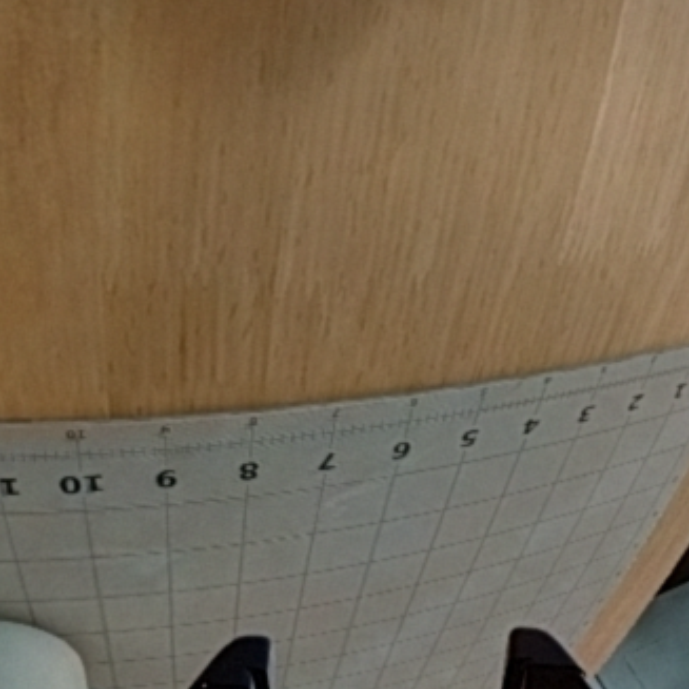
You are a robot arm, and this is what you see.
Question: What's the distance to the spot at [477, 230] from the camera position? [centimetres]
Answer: 20.0 centimetres.

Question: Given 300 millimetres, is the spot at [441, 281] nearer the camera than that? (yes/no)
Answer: Yes.

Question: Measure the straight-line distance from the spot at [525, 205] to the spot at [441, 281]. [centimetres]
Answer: 3.2 centimetres.

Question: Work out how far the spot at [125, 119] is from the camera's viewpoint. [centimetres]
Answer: 14.9 centimetres.

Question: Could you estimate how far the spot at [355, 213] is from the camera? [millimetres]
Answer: 183 millimetres.

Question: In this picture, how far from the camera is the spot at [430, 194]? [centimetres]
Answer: 18.7 centimetres.

